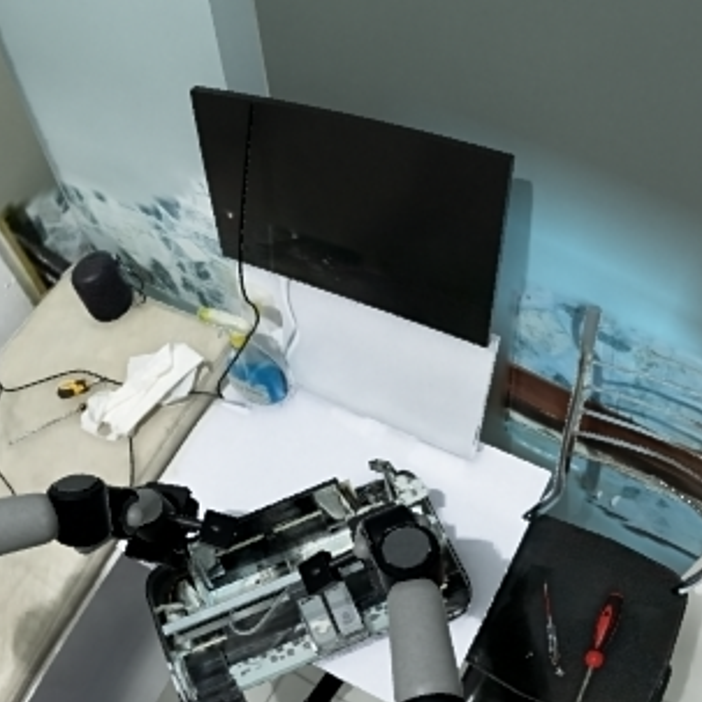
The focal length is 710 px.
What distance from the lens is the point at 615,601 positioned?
0.954m

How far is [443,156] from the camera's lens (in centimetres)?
76.7

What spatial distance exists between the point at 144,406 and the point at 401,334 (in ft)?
1.559

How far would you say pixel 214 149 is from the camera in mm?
944

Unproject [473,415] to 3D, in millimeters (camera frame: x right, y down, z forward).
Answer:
(185, 97, 1059)

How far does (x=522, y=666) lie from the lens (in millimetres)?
939

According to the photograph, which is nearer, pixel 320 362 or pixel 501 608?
pixel 501 608

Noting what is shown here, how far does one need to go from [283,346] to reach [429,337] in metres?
0.294

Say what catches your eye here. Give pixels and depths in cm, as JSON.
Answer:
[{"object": "black panel", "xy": [422, 193], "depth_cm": 81.8}, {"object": "white crumpled tissues", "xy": [119, 411], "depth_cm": 120.2}, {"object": "black chair", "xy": [633, 682], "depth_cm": 90.1}, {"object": "black cylinder speaker", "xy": [114, 300], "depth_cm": 130.5}]

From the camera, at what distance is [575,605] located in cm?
98.3

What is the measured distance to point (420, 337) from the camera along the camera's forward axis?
101.4cm

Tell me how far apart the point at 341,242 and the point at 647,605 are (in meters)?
0.704

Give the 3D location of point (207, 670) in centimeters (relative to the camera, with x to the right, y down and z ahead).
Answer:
(-21.9, 45.3, 94.6)

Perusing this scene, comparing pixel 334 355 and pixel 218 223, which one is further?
pixel 334 355

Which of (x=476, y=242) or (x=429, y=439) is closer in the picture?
(x=476, y=242)

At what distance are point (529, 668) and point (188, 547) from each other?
524 mm

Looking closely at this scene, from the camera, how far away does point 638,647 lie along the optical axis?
931 mm

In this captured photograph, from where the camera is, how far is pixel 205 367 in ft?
4.051
